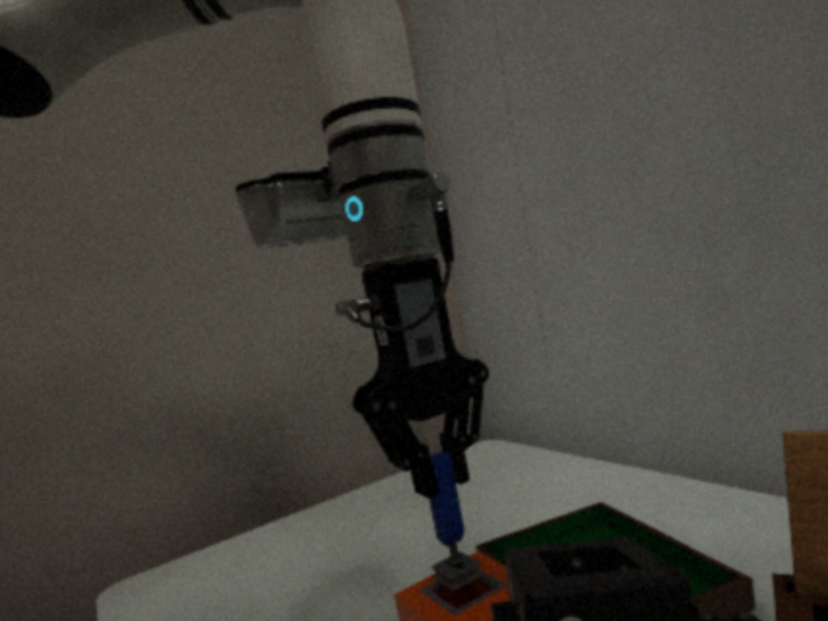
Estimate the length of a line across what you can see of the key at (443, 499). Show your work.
True span ~ 7.9 cm
Edges: (435, 452), (456, 566)
Apparent span = sqrt((456 - 435)**2 + (566 - 452)**2) = 116 px
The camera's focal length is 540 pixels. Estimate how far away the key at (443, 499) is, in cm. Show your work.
Depth = focal length * true span / apparent span = 540 * 7.9 / 116 = 36.8 cm
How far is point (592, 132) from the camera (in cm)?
61.9
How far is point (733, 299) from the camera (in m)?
0.533
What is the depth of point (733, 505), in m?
0.538
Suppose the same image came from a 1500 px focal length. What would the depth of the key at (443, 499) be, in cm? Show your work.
Depth = focal length * true span / apparent span = 1500 * 7.9 / 116 = 102.2 cm
